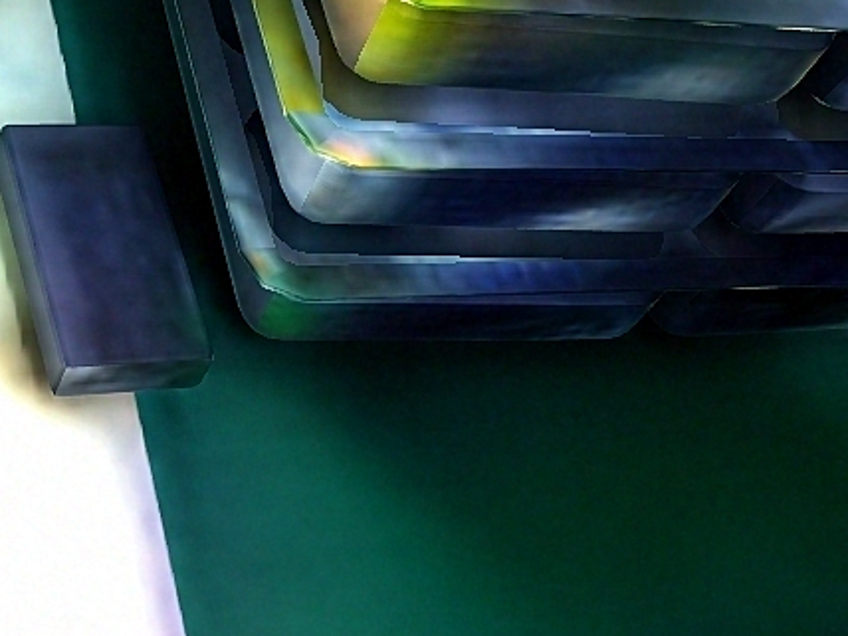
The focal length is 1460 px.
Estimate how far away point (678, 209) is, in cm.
23.0
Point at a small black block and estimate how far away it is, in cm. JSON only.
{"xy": [86, 318], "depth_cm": 22.1}
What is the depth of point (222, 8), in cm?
24.2
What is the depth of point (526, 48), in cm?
19.6
